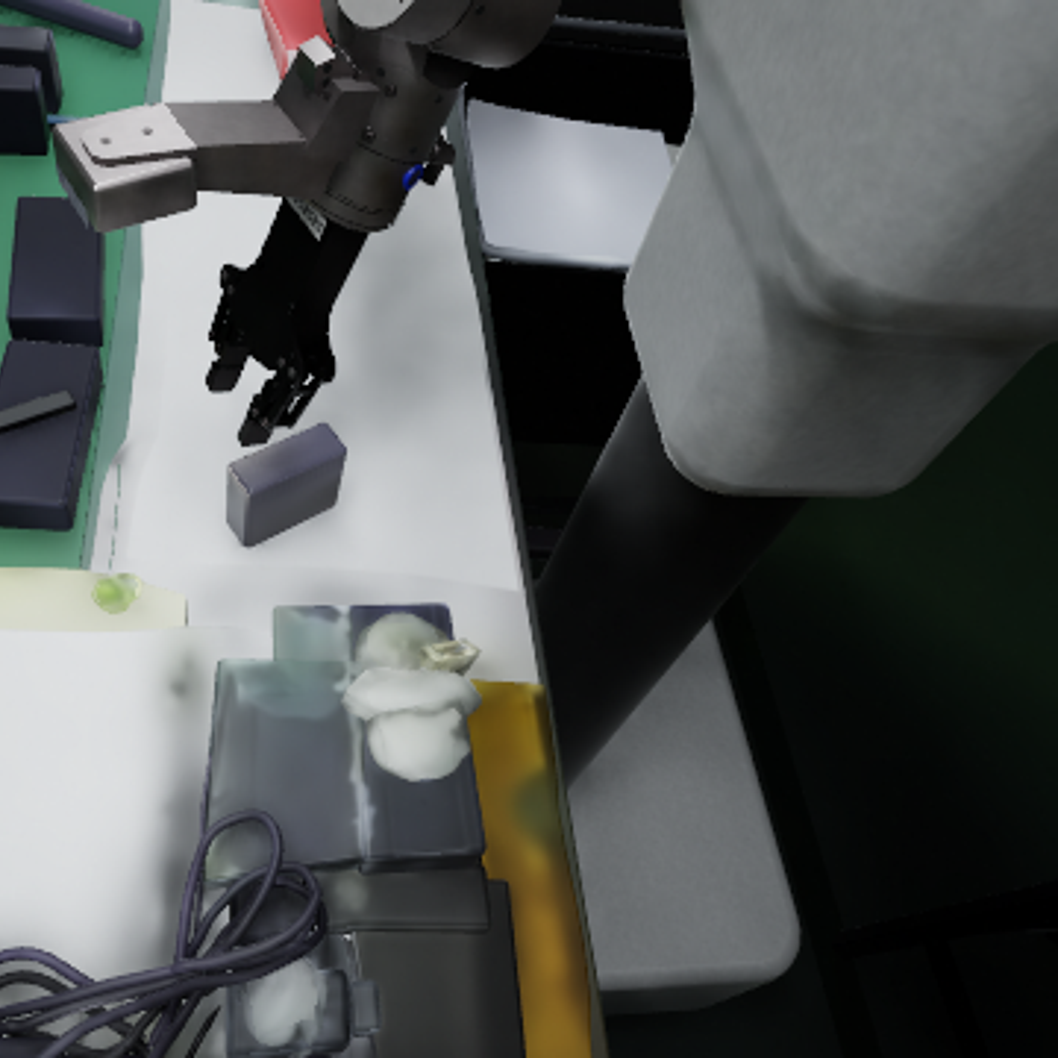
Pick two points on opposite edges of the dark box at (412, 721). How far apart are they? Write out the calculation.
True size ≈ 14.5 cm
Opposite edges: (409, 603), (417, 872)
Apparent size = √((417 − 409)² + (872 − 603)²) = 269 px
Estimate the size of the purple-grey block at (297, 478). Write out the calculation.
True size ≈ 8.4 cm
Opposite edges: (226, 511), (346, 457)
Apparent size = √((346 − 226)² + (511 − 457)²) = 132 px
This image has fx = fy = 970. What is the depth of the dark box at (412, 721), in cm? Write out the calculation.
Depth = focal length × true size ÷ apparent size = 970 × 14.5 ÷ 269 = 52.3 cm
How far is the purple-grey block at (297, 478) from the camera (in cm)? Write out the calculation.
Depth = focal length × true size ÷ apparent size = 970 × 8.4 ÷ 132 = 61.7 cm
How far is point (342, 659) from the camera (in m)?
0.524
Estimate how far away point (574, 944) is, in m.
0.521
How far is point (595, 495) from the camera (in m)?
0.673
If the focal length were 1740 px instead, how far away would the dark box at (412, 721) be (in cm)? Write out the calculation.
Depth = focal length × true size ÷ apparent size = 1740 × 14.5 ÷ 269 = 93.8 cm
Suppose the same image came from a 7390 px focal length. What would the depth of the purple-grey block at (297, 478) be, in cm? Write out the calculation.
Depth = focal length × true size ÷ apparent size = 7390 × 8.4 ÷ 132 = 470.3 cm
